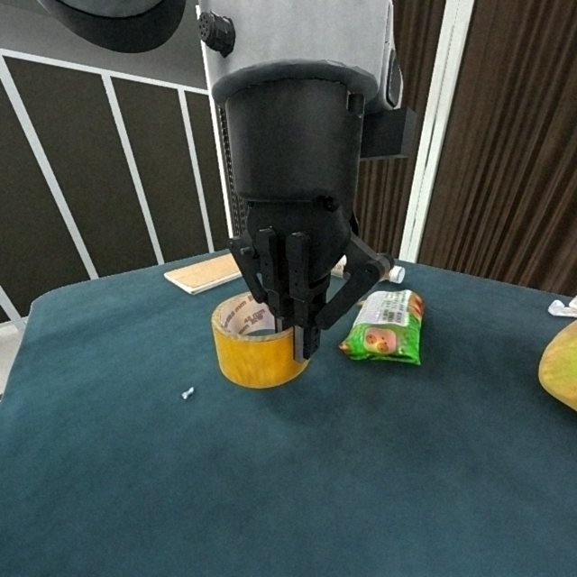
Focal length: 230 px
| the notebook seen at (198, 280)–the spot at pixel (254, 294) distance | 35.0 cm. |
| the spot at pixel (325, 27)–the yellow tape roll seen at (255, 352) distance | 17.4 cm. |
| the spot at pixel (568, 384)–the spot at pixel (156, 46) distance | 41.0 cm. |
